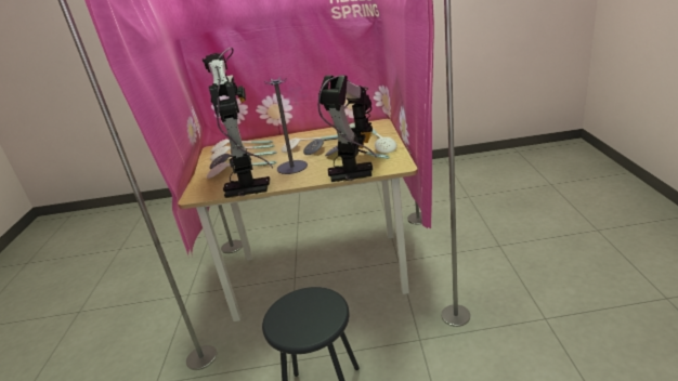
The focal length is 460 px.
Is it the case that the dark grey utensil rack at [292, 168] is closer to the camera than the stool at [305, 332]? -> No
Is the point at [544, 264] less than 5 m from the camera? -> Yes
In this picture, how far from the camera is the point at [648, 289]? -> Roughly 2.14 m from the viewpoint.
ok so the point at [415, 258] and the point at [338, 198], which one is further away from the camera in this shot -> That's the point at [338, 198].
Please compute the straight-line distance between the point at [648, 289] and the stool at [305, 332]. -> Straight line: 1.71 m.
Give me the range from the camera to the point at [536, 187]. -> Approximately 3.13 m.
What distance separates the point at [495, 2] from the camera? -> Somewhere near 3.21 m.
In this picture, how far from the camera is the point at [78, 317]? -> Close to 2.63 m.
